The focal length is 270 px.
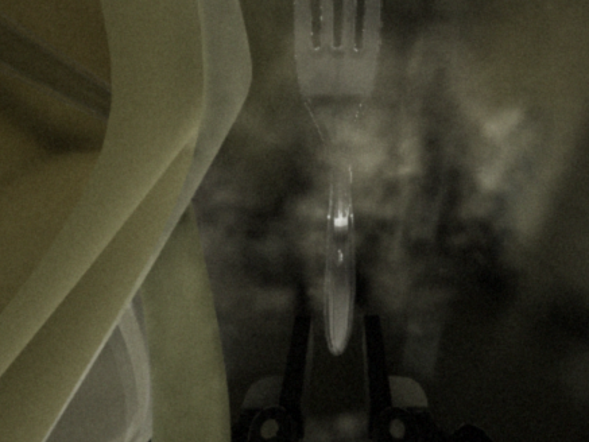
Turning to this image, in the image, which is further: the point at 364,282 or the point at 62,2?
the point at 364,282

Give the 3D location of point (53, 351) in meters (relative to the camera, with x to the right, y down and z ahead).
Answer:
(-0.023, 0.013, 0.033)

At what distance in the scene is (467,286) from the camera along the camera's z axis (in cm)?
10.1

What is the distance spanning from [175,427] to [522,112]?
112 millimetres

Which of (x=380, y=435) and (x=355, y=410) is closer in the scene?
(x=380, y=435)

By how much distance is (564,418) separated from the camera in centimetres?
6.8

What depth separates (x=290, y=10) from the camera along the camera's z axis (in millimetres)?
73

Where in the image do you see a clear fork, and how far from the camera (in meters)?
(337, 99), 0.082 meters

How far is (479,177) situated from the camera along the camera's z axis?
0.082 m

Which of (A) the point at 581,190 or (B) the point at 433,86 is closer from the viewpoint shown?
(A) the point at 581,190

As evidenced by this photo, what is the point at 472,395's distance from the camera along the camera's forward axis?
0.369ft

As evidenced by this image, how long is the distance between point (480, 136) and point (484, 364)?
0.095 m

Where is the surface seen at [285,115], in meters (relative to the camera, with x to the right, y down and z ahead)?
(-0.001, -0.035, 0.087)

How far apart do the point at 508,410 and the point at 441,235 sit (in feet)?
0.231

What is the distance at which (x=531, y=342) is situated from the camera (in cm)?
7.7

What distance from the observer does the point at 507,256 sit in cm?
8.3

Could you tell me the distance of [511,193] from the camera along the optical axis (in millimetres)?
76

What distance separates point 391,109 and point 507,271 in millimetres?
71
